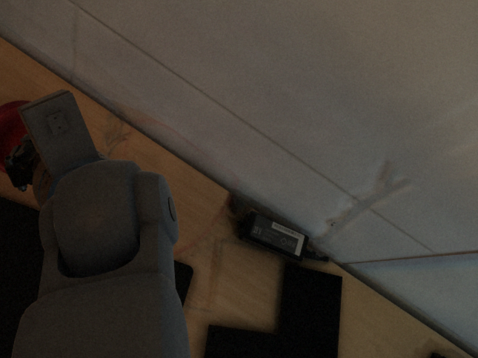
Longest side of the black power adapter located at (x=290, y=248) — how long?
Around 6.2 inches, longest side.

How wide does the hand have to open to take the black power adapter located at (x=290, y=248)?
That'd be about 1.8 inches.

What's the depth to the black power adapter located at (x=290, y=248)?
29.7 inches, roughly.

